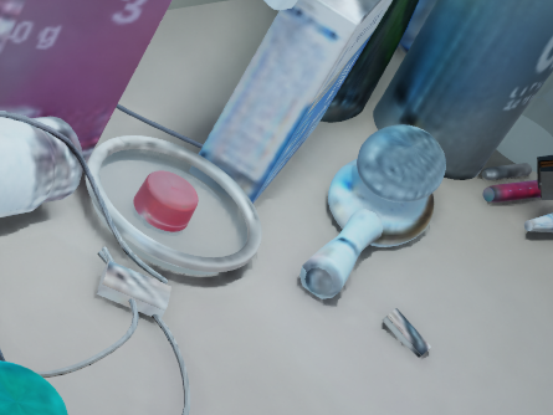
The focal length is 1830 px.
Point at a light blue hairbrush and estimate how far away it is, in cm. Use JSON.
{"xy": [406, 165], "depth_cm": 102.7}
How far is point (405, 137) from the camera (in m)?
1.05
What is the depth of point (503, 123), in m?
1.10
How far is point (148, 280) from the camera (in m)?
0.90
